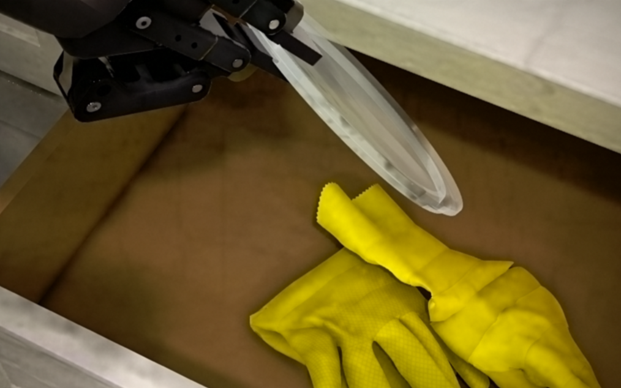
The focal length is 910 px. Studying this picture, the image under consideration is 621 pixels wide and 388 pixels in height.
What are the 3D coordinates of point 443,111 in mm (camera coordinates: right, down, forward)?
(111, -69, 762)

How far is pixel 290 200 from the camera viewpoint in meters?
0.703

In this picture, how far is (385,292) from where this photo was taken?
60.1 centimetres

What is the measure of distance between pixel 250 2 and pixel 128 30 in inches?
1.85

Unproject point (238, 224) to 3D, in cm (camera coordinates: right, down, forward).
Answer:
(-5.5, 2.3, 68.8)

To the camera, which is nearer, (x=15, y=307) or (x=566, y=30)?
(x=15, y=307)

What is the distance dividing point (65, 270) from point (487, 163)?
0.339 meters

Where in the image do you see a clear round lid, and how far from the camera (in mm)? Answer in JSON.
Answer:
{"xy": [357, 98], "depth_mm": 451}

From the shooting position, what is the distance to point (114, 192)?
0.688 m

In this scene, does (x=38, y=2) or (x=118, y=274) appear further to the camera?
(x=118, y=274)

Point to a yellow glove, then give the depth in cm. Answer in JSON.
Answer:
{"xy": [523, 323], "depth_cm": 58.4}

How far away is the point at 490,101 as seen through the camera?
541 mm

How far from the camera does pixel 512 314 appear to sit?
0.590 m

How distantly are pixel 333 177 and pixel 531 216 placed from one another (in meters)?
0.157

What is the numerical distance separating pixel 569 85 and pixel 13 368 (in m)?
0.360

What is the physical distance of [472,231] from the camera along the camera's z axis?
2.276ft

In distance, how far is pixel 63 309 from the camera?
0.641 meters

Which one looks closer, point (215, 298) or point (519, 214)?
point (215, 298)

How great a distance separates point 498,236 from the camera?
0.692 meters
